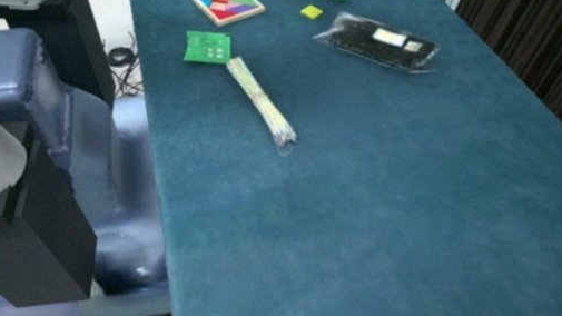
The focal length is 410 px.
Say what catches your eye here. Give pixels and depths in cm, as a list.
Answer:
- wooden tangram board (238, 16): 87.4 cm
- green flat sachet (209, 47): 80.3 cm
- black bag (382, 50): 80.6 cm

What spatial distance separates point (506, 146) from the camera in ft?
2.32

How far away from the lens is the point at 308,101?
0.74m

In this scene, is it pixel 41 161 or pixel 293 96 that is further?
pixel 293 96

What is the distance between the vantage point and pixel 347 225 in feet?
1.94

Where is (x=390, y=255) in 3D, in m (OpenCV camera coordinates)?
(0.147, 0.132, 0.566)

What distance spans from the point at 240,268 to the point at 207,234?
6.8 cm

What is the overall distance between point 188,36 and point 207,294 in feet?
1.72

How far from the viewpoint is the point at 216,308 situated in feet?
1.65

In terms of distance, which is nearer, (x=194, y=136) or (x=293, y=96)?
(x=194, y=136)

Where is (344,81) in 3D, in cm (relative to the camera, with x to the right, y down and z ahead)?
(11.8, -14.2, 78.0)

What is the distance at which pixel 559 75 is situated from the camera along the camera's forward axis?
107.6cm

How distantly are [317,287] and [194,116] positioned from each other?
0.35 metres

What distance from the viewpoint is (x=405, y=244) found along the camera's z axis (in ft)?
1.90

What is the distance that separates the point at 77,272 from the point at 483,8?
121.3cm

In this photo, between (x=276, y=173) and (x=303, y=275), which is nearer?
(x=303, y=275)

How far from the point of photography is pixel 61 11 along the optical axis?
84.3 centimetres

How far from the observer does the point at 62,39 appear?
90.9 cm
